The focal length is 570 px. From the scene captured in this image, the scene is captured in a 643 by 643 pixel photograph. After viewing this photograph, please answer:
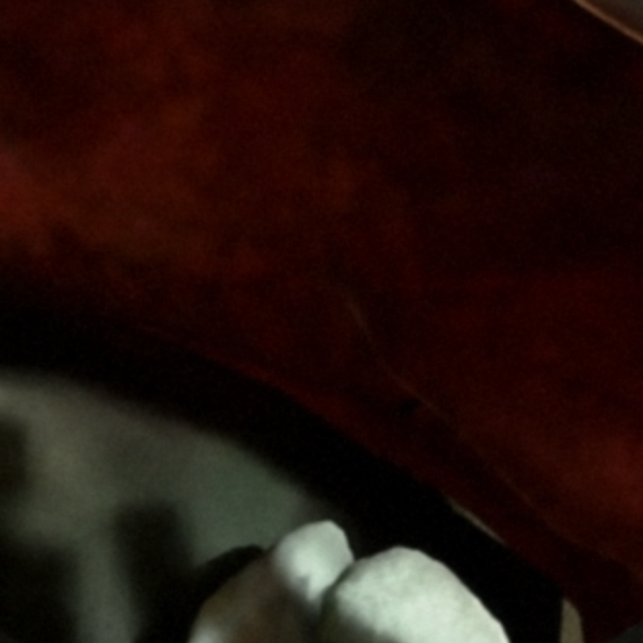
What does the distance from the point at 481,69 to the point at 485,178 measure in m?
0.03

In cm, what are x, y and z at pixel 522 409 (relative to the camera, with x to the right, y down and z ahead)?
(5.8, 2.3, 15.7)

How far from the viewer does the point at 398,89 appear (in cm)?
11.3

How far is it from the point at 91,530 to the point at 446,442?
140 millimetres

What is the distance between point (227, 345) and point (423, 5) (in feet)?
0.52

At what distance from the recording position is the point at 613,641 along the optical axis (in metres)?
0.06

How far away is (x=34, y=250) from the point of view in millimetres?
212

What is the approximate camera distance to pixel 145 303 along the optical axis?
8.53 inches

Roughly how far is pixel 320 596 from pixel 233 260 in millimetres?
119

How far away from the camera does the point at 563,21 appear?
8.7cm

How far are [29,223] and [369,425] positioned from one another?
157mm

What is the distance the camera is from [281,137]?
0.14 meters

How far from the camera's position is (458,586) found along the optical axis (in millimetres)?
117

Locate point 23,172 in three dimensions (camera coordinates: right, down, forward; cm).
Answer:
(-10.3, -5.7, 18.1)

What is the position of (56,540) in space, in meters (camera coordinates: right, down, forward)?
(-0.077, 0.063, 0.146)

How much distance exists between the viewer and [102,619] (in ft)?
0.44

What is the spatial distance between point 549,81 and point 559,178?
1.04 inches

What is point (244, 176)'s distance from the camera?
0.489ft
